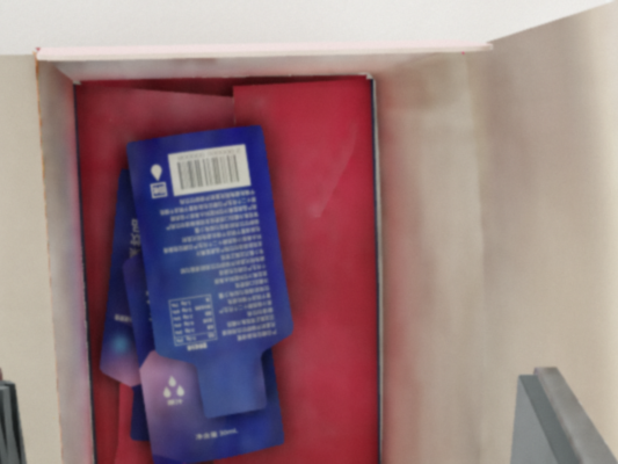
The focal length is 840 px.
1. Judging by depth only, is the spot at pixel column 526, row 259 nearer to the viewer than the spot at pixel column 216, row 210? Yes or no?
Yes
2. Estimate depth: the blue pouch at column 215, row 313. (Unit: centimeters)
About 39.6 cm
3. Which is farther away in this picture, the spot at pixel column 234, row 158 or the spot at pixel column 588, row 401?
The spot at pixel column 234, row 158
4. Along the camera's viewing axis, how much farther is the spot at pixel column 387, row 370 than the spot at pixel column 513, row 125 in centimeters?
About 16.6 cm
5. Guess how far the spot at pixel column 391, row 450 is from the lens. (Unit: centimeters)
About 43.9 cm
